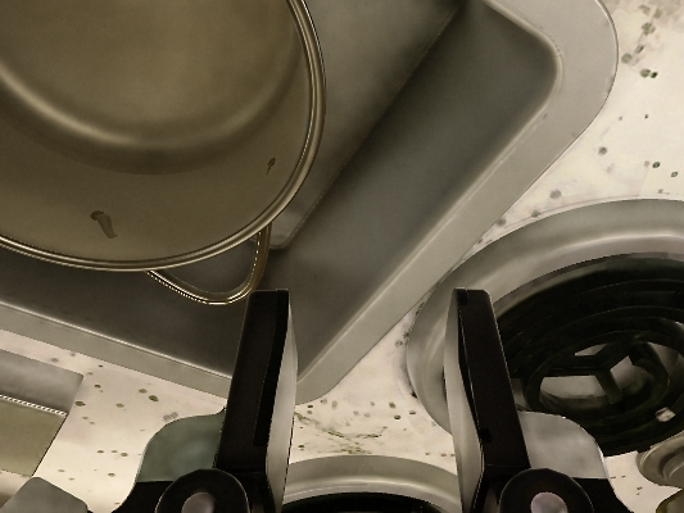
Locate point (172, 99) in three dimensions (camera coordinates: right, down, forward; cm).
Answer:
(-6.2, -5.8, 23.6)

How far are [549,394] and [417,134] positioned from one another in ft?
0.364

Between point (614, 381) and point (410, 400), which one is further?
point (410, 400)

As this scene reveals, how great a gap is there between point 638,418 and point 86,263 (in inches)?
8.21

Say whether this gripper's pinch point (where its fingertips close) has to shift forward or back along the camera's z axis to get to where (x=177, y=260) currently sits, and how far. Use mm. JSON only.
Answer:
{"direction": "forward", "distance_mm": 86}

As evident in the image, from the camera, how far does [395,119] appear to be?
23.2 cm

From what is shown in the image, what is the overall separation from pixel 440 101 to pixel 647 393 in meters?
0.129

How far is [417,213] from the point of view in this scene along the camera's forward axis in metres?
0.201

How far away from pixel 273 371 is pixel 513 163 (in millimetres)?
105

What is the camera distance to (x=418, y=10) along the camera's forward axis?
21.5 cm

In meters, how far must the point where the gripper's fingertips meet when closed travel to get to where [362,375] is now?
0.125

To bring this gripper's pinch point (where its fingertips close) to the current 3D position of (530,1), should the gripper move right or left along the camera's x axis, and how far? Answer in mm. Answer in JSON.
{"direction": "right", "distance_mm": 38}

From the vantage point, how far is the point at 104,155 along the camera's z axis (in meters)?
0.243

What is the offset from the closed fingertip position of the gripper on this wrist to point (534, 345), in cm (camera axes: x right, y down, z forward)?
(5.7, 1.7, 8.1)

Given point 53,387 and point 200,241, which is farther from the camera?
point 53,387

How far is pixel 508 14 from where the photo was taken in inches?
5.80

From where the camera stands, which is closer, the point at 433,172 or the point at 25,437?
the point at 433,172

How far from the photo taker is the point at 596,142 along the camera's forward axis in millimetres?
174

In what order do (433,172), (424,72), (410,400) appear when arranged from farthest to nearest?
(410,400), (424,72), (433,172)

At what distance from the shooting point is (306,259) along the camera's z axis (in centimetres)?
26.4

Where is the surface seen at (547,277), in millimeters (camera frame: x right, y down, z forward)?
(66, 7, 201)

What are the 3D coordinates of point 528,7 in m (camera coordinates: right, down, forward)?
(0.043, -0.058, 0.146)

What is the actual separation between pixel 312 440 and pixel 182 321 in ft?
0.260

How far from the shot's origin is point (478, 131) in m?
0.185

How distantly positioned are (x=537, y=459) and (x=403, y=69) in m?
0.170

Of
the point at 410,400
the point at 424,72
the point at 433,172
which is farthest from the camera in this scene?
the point at 410,400

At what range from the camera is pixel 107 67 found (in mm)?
227
